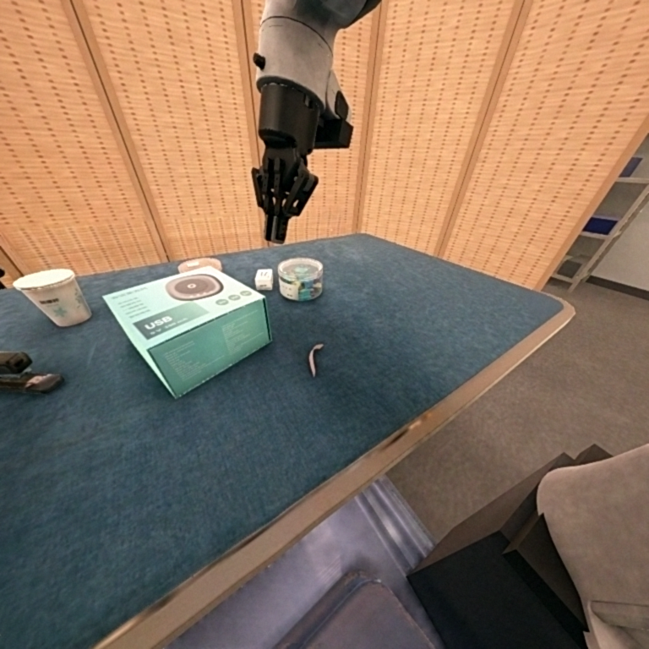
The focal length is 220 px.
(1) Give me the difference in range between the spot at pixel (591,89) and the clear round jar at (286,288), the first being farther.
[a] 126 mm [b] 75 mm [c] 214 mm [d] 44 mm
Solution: [c] 214 mm
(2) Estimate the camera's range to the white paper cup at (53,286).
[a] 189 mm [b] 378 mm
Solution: [b] 378 mm
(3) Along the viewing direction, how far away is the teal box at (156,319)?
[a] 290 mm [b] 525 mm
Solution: [a] 290 mm
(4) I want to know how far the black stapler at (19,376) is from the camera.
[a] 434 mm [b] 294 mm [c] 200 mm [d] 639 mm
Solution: [b] 294 mm
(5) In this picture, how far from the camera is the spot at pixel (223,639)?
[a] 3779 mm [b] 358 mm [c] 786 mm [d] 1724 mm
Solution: [b] 358 mm
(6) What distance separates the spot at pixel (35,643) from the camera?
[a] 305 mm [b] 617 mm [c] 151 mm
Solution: [c] 151 mm
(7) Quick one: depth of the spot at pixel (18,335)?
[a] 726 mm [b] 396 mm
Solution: [b] 396 mm
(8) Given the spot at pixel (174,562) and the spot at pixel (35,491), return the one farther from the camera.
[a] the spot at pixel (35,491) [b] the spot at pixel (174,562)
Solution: [a] the spot at pixel (35,491)
